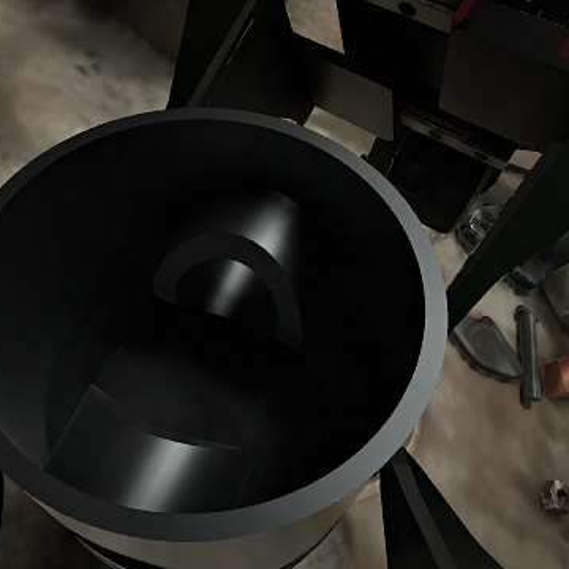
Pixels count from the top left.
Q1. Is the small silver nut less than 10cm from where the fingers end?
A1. No

